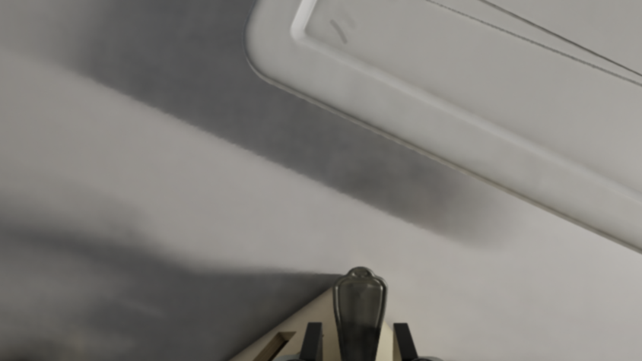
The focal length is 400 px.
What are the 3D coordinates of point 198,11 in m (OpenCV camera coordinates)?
(-0.096, -0.133, 0.326)

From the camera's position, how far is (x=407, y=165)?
324 mm

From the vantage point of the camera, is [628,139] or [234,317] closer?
[628,139]

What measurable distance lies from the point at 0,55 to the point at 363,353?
1.186 feet

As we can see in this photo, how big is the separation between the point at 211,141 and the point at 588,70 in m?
0.264

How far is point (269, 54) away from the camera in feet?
0.652

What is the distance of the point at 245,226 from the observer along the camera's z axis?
33.8 cm

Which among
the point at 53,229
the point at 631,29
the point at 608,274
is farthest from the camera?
the point at 53,229

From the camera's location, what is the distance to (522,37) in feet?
0.639

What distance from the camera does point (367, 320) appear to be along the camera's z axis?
7.42 inches

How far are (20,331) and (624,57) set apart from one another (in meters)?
0.478

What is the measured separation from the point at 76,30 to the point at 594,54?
1.191 feet

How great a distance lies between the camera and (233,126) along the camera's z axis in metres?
0.332

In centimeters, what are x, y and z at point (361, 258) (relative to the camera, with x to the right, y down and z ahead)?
(3.4, 6.4, 33.4)

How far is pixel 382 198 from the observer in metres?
0.328

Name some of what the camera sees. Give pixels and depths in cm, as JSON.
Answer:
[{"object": "metal utensil", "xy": [354, 306], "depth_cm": 18.7}]

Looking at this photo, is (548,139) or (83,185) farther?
(83,185)

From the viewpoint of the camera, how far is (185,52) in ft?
1.080
